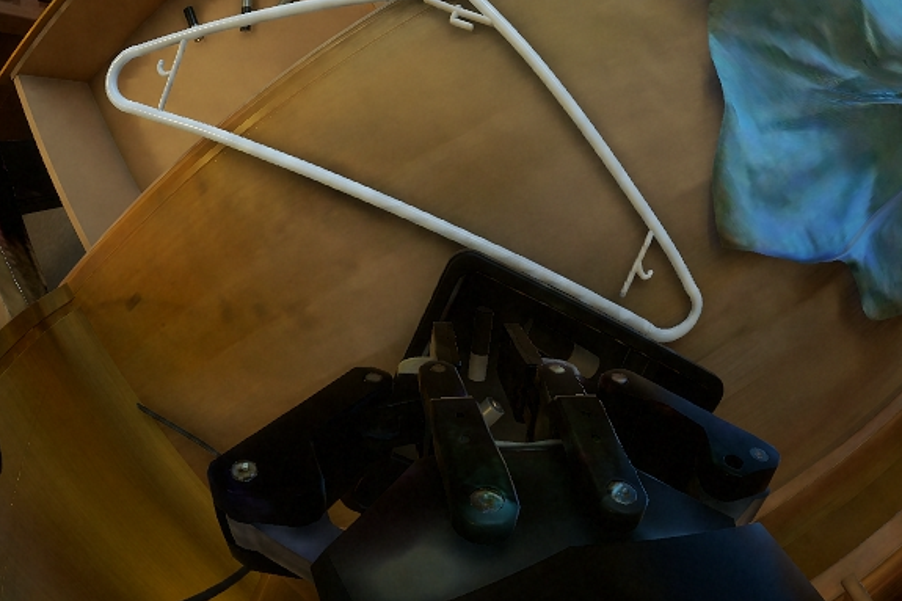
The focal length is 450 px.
Should the arm shift up or down, in the image from its camera, to be aimed at the surface at column 198, row 77?
up

To aim at the white hanger at pixel column 532, row 60, where should the TCP go, across and up or down? I need it in centimetres. Use signs: + is right and down.
4.1, -12.4

how should u move the fingers to reach the surface at column 857, row 52 (side, height, depth)
I need it in centimetres. Positive means right and down and forward.
24.0, -16.4, 2.3

